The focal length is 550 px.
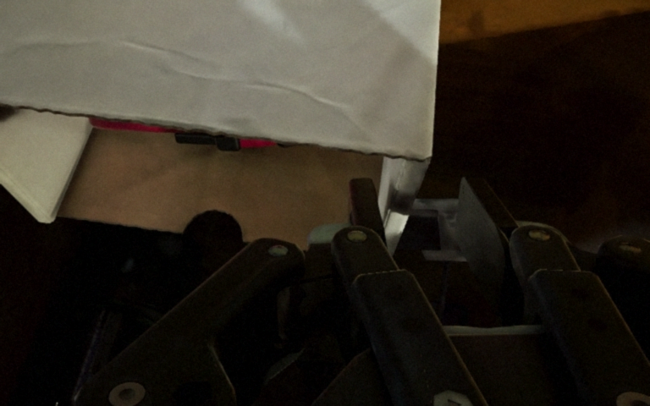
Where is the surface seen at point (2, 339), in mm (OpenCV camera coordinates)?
(-213, 90, 359)

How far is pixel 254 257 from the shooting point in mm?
118

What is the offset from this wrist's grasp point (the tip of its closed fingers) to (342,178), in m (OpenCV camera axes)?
(-0.020, -0.012, 0.060)

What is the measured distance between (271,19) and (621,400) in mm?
135

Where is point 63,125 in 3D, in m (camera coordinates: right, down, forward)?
(-0.105, -0.031, 0.218)

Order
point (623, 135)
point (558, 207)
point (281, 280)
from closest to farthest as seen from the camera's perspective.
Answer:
point (281, 280) < point (623, 135) < point (558, 207)

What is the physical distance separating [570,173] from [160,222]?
20.6 cm

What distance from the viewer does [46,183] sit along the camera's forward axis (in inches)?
8.37

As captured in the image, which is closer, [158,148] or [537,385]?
[537,385]

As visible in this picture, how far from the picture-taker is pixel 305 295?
0.120m

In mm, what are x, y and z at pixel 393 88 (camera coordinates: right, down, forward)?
(19, -32, 153)

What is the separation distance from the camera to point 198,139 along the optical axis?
0.231m

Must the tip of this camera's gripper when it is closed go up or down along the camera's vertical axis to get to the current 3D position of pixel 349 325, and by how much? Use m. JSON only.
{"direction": "down", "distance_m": 0.028}

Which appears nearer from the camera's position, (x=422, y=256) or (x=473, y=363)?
(x=473, y=363)

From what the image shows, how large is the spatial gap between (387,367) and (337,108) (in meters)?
0.084

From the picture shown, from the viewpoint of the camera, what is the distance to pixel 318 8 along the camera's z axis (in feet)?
0.551

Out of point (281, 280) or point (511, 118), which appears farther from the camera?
point (511, 118)

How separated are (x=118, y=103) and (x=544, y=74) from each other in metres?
0.167

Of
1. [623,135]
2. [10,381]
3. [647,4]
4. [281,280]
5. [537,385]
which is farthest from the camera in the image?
[10,381]

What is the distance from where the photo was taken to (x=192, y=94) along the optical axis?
15.1cm

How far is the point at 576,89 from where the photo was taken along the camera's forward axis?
22.9 centimetres

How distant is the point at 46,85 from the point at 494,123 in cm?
18.9

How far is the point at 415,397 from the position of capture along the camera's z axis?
7.5 cm

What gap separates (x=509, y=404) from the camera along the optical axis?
0.082 meters

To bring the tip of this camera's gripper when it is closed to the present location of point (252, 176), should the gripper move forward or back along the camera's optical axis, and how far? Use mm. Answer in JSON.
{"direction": "forward", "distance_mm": 60}

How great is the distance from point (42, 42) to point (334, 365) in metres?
0.324

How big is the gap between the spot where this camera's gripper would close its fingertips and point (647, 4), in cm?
11.0
